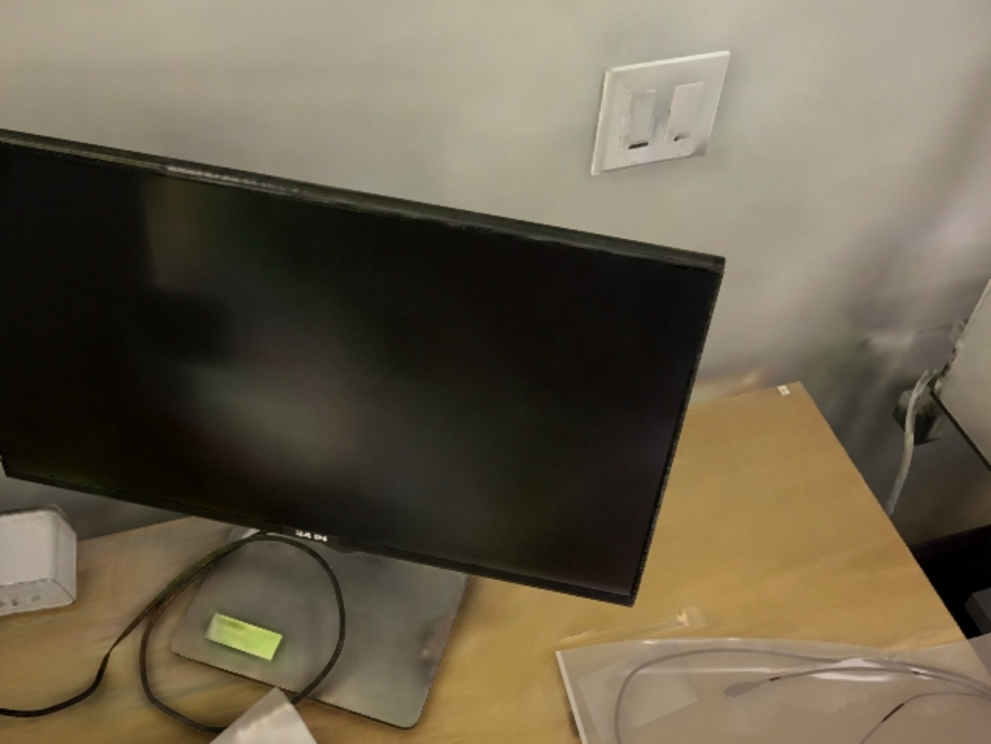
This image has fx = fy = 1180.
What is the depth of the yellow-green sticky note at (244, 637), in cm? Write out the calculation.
Actual size ≈ 6.5 cm
Endpoints: (209, 626), (275, 648)
Size in the image = √((275 - 209)² + (648 - 626)²) = 70 px
Depth = focal length × actual size / size in the image = 1180 × 6.5 / 70 = 109.6 cm
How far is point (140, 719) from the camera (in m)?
1.029
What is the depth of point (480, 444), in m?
0.838
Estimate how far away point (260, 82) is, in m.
0.910
